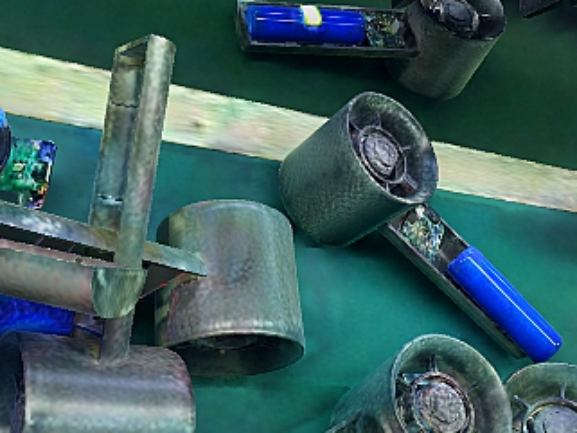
Operator: depth of the grey fan housing at [374, 146]
(in cm) Round it. Just the number.
Robot: 36
Operator: Can you tell how far point [182, 17] is from the camera in cm? Round it. Just the number.
Robot: 44
Operator: Between point [274, 351] and point [426, 53], which is nearer the lens?
Robot: point [274, 351]
Operator: Is point [342, 27] or point [213, 277] the nearer one?
Robot: point [213, 277]
